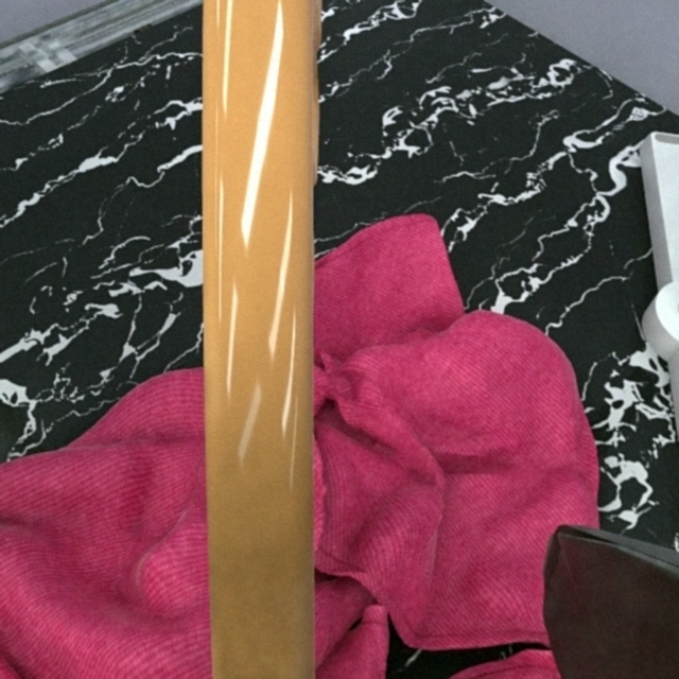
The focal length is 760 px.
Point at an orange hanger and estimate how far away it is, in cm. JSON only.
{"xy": [245, 502], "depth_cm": 9.1}
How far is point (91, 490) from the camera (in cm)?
38.4
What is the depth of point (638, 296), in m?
0.531
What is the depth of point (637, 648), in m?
0.071
